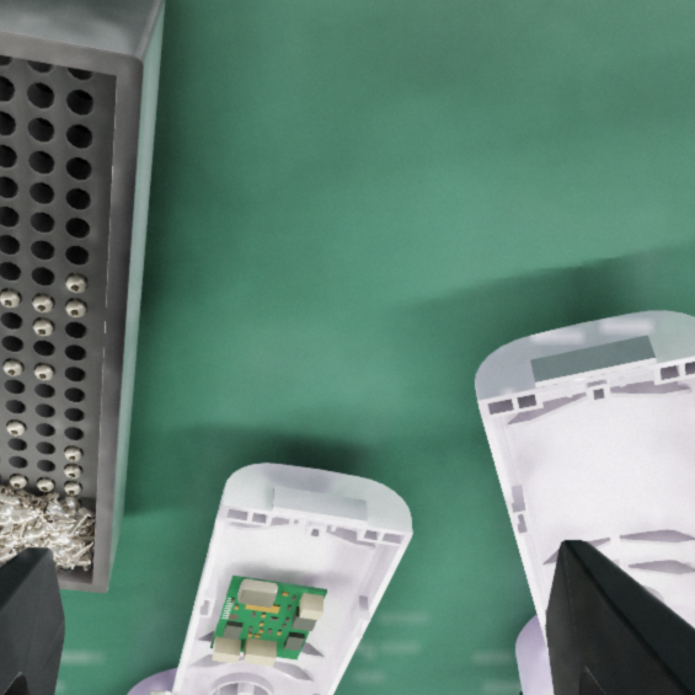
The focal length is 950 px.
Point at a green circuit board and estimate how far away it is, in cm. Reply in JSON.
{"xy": [282, 632], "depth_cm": 23.9}
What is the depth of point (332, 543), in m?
0.222
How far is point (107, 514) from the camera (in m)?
0.201
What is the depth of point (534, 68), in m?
0.153
